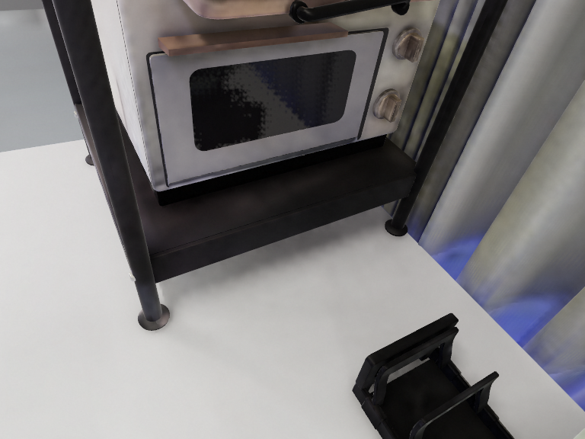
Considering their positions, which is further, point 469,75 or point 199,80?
point 469,75

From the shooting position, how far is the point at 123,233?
0.345 m

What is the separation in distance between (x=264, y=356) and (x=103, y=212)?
0.311 m

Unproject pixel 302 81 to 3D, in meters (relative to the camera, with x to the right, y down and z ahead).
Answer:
(0.010, -0.138, 0.403)

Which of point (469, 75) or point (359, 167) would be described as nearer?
point (469, 75)

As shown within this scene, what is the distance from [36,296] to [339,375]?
353 mm

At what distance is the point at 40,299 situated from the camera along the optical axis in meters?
0.460

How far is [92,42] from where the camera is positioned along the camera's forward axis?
23.4 cm

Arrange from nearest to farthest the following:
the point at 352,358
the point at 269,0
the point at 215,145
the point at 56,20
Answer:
the point at 269,0 → the point at 215,145 → the point at 352,358 → the point at 56,20

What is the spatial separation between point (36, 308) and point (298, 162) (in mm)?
342

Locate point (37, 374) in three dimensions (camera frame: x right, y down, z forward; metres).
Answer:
(-0.253, 0.154, 0.400)

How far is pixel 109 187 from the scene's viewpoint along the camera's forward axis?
0.308 meters

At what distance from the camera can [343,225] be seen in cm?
60.2

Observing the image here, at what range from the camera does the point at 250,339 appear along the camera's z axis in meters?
0.453

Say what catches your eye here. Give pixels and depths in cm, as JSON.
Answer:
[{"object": "black dish rack", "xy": [434, 385], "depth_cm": 43.1}, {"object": "black metal shelf", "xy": [326, 193], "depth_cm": 48.0}]

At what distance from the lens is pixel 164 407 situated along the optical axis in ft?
1.286

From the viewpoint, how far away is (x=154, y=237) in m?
0.407

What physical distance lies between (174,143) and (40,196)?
12.54 inches
